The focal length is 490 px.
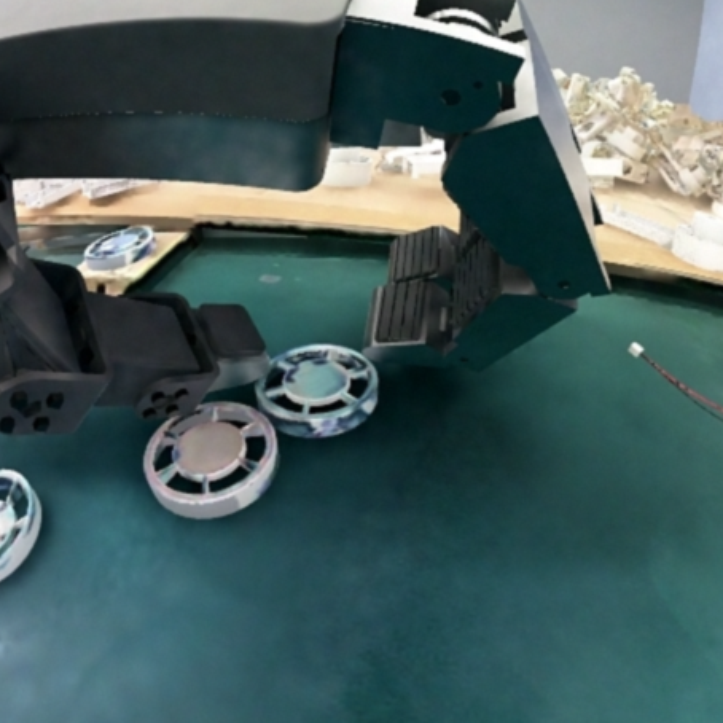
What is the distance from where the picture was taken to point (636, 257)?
22.4cm

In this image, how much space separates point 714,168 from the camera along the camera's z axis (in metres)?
0.426

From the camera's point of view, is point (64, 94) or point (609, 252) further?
point (609, 252)

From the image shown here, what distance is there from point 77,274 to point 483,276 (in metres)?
0.102

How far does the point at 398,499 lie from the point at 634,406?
9.4 centimetres

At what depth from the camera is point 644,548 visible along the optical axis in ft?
0.352

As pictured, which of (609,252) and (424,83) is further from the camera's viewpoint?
(609,252)

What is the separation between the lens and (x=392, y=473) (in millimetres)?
132

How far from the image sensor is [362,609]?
9.9 cm

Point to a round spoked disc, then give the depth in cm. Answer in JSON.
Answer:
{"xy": [316, 387], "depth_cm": 15.1}

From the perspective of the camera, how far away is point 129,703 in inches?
3.08

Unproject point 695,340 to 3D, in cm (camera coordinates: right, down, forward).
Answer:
(15.5, -1.4, 19.1)

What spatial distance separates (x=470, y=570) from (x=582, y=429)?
6.6 cm

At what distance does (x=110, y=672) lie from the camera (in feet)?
0.274

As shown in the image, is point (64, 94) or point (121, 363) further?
point (121, 363)

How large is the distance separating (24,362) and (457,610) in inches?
4.18

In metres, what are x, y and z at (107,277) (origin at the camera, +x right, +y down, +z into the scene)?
(-0.123, -0.043, 0.214)

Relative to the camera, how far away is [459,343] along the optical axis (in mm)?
139
